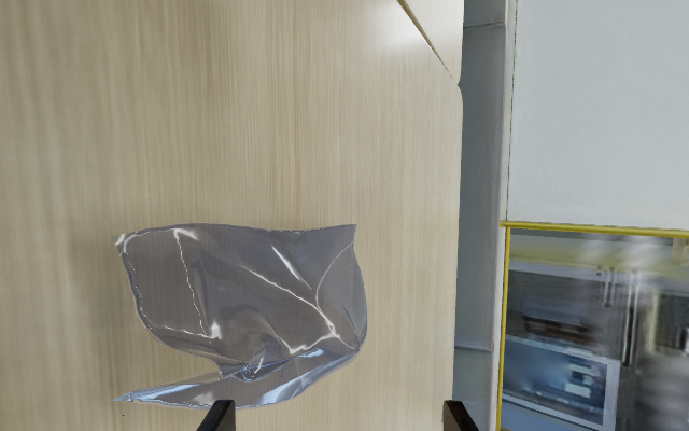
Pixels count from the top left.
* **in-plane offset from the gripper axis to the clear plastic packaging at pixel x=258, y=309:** 0.038 meters left, 0.039 meters up
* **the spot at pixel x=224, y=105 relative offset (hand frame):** 0.068 meters left, 0.146 meters up, 0.049 meters forward
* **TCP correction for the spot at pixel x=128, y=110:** 0.095 meters left, 0.131 meters up
